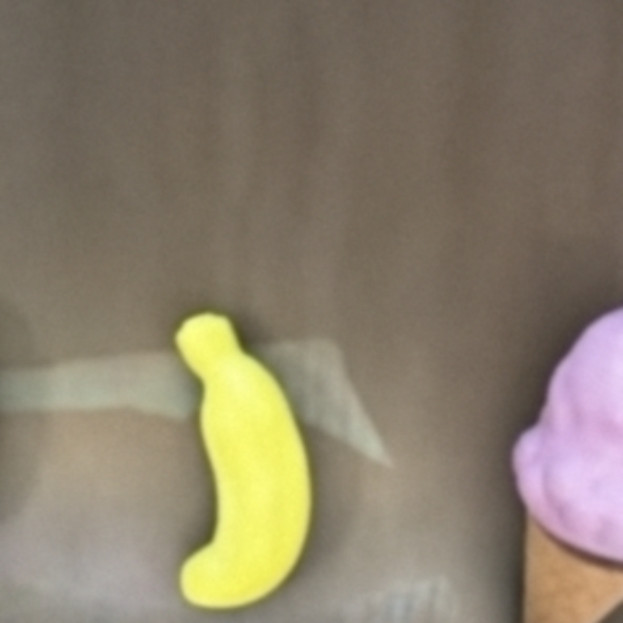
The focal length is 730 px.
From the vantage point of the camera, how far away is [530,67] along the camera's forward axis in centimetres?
16.1

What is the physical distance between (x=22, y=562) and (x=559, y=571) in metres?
0.136

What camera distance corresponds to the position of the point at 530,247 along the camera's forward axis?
0.550 feet

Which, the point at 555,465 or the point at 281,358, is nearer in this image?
the point at 555,465

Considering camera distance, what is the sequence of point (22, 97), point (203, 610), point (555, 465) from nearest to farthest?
point (555, 465) → point (22, 97) → point (203, 610)

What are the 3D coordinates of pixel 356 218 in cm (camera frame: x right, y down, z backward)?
(1.1, -2.1, -16.9)

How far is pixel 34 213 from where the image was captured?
0.570 ft

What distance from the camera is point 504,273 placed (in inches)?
6.65

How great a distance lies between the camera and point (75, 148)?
171mm

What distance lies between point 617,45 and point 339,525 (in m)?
0.129

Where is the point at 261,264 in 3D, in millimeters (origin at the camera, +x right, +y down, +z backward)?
(-11, -11, -172)

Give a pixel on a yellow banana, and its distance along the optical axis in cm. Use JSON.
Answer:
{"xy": [249, 463], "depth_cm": 15.8}

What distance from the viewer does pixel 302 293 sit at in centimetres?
17.3

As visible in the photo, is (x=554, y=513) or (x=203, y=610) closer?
(x=554, y=513)

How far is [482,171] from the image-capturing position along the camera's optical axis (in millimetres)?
165

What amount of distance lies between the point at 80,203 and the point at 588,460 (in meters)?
0.125

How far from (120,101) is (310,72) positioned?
0.139 ft

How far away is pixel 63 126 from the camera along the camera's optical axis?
17.0 cm
